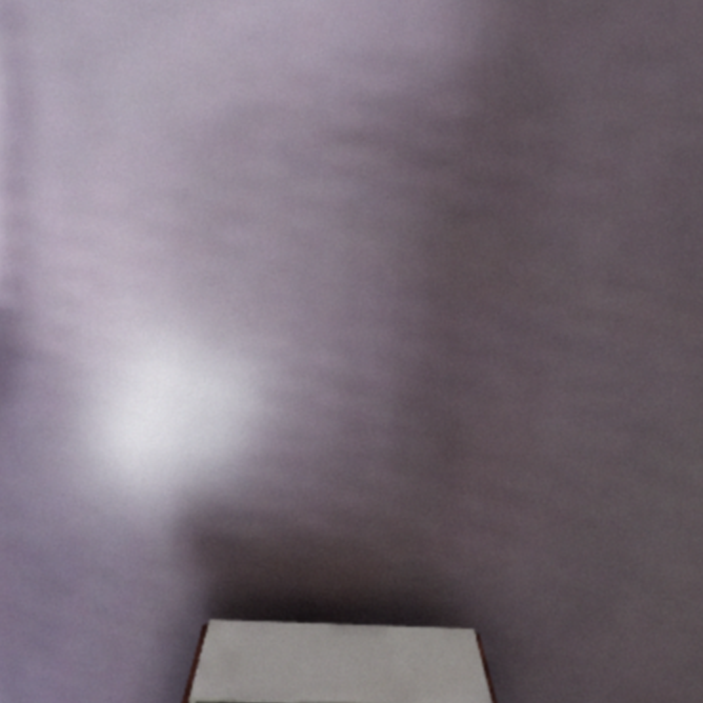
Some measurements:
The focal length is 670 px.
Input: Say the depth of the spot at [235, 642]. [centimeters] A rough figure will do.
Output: About 8 centimeters from the camera.
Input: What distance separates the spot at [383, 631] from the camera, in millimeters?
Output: Its depth is about 80 millimeters.
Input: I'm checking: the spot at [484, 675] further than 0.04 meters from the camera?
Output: yes
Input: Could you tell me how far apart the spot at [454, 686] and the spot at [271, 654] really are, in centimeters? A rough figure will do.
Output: They're about 2 centimeters apart.
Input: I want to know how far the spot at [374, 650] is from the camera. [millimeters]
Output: Looks like 77 millimeters.
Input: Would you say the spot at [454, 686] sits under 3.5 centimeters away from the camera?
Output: no
